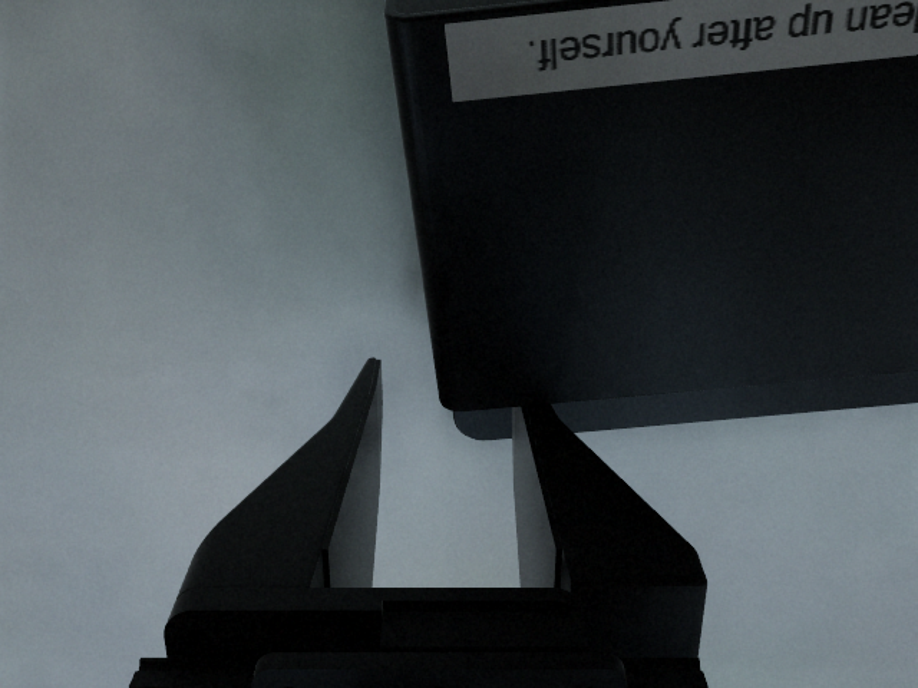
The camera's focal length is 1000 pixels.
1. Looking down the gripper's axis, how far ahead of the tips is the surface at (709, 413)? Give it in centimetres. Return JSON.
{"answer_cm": 1.9}
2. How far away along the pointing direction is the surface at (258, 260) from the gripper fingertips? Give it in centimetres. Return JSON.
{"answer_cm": 1.0}
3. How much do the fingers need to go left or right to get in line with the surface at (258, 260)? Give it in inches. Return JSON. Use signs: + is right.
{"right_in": -1.6}
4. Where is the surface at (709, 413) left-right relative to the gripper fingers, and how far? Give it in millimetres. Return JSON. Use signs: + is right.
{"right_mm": 64}
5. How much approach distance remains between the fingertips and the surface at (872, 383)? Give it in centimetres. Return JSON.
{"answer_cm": 1.8}
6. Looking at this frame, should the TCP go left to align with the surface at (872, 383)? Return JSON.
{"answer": false}
